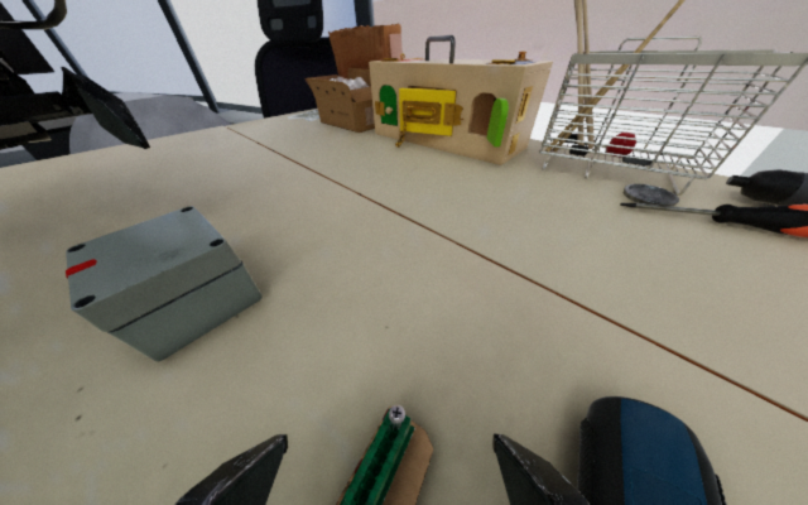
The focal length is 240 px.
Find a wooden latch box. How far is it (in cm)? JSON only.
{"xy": [414, 97], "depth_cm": 41.6}
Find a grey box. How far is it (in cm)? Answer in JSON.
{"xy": [147, 333], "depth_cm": 14.8}
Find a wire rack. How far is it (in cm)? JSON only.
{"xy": [641, 58], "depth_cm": 26.2}
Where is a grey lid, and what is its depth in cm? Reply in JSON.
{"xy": [126, 282], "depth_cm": 13.5}
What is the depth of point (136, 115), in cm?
65.5
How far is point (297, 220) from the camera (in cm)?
28.9
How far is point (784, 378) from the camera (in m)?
0.146
